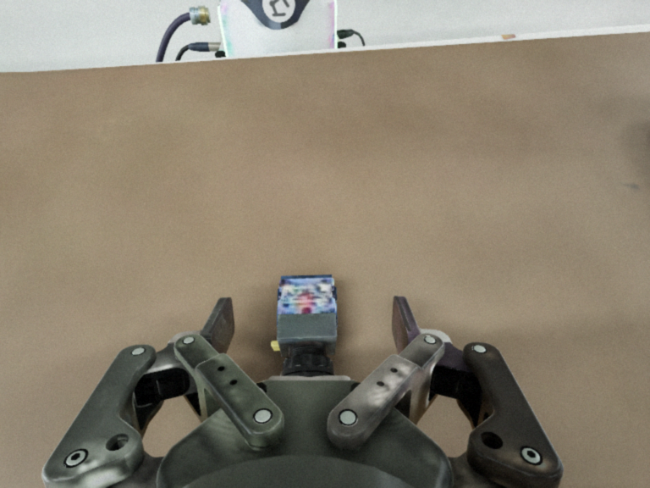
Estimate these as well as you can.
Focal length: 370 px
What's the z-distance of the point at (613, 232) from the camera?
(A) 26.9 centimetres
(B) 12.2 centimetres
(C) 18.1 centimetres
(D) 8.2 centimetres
(A)
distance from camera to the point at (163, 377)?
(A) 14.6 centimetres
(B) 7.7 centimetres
(A)
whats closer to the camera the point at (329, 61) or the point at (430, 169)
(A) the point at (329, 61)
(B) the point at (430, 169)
(B)
